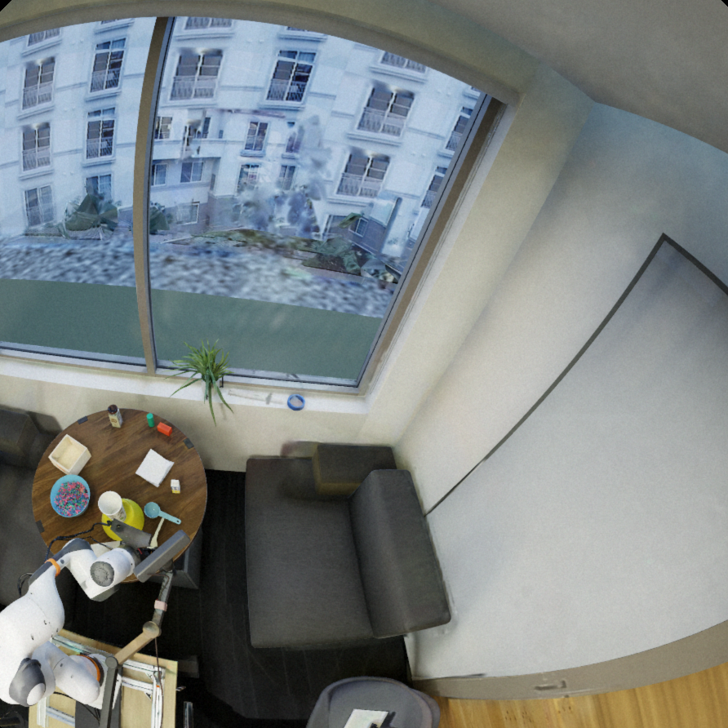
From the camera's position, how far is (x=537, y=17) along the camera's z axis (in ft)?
1.601

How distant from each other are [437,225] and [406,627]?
1.798 metres

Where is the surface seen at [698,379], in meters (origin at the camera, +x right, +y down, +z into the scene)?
(0.860, 0.037, 0.618)

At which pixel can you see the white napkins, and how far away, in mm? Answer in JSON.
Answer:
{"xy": [154, 474], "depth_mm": 1157}

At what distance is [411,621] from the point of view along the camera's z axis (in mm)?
1304

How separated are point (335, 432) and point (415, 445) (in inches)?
19.65

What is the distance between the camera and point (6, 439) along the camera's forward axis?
127.7 cm

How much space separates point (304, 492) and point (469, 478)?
101.7 cm

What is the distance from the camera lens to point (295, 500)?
196.3cm

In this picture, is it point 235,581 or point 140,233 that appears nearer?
point 140,233

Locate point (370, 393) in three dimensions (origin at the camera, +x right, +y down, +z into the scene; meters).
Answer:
(0.039, 0.166, 1.958)

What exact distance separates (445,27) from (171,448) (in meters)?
1.833

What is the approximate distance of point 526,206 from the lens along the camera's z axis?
4.038ft

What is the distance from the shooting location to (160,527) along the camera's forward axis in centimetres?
102.7

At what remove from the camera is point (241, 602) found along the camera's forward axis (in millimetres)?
1704

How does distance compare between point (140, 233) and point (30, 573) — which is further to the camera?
point (140, 233)

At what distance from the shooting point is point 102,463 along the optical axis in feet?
3.626

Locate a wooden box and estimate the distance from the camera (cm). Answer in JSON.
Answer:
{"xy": [73, 453], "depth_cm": 106.7}

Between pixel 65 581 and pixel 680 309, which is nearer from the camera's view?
pixel 680 309

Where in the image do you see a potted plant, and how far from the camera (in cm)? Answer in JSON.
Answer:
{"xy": [206, 377], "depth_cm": 162.2}
